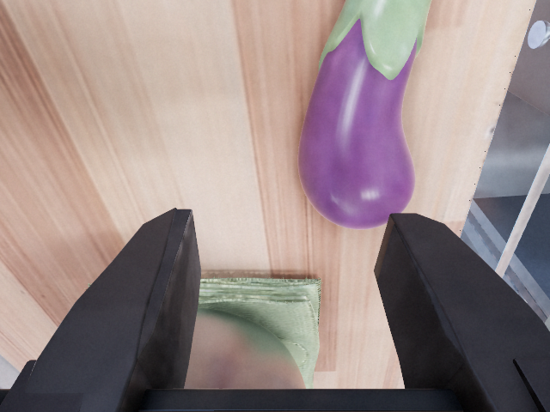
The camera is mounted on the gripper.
the purple brinjal at (367, 182) compared to the spot at (206, 353), nearer: The purple brinjal at (367, 182).
camera-to-spot at (295, 287) distance: 14.6 centimetres.
point-to-point distance the spot at (400, 244)–the purple brinjal at (367, 182): 2.8 centimetres.
camera depth of the spot at (511, 284): 35.0 centimetres.
the spot at (400, 244) or the spot at (272, 349) in front: The spot at (400, 244).
measured depth of the spot at (359, 112): 8.8 centimetres.
the spot at (320, 177) z distance from camera: 10.1 centimetres.
